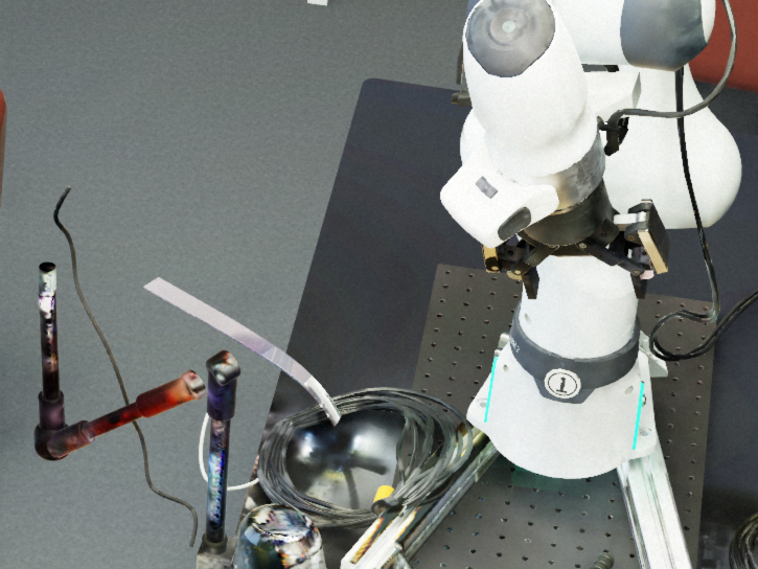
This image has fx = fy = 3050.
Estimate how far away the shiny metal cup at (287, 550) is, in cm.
291.0
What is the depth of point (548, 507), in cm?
299.8
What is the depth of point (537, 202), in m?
2.358
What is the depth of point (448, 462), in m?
2.964
